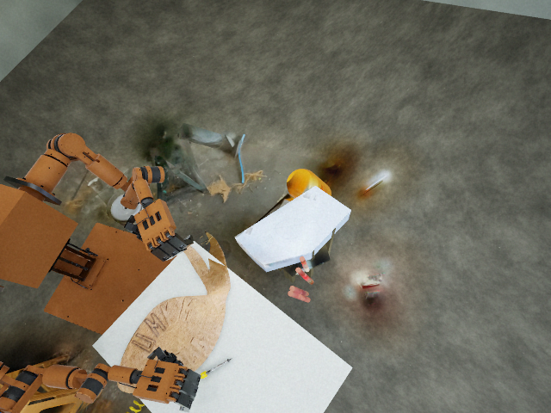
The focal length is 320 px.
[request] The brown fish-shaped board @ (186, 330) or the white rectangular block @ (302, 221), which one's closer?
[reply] brown fish-shaped board
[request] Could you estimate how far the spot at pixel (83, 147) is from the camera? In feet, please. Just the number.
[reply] 4.3
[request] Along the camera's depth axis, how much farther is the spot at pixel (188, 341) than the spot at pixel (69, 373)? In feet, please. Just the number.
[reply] 0.7
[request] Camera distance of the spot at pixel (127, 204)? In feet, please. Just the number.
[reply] 4.7
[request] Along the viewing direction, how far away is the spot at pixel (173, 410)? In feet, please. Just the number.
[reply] 4.0
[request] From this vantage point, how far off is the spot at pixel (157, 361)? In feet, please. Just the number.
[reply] 3.7
